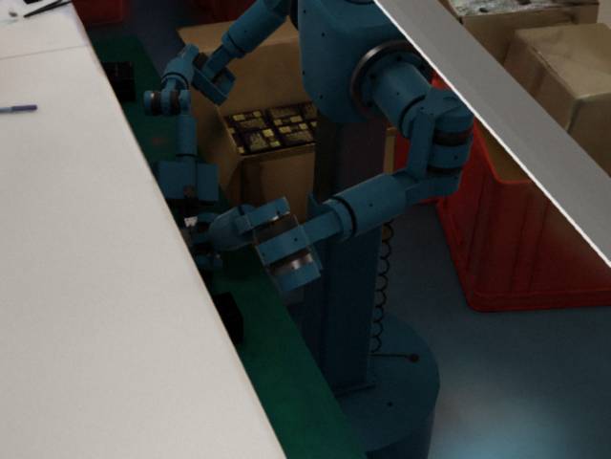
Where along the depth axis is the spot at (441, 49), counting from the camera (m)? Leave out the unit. 1.22
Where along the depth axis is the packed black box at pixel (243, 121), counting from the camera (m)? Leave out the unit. 3.29
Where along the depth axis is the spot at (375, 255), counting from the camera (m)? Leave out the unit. 2.69
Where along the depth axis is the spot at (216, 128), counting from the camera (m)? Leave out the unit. 2.95
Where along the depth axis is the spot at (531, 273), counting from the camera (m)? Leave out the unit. 3.55
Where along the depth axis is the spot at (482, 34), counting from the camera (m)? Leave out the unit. 3.51
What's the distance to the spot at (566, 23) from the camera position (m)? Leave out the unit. 3.55
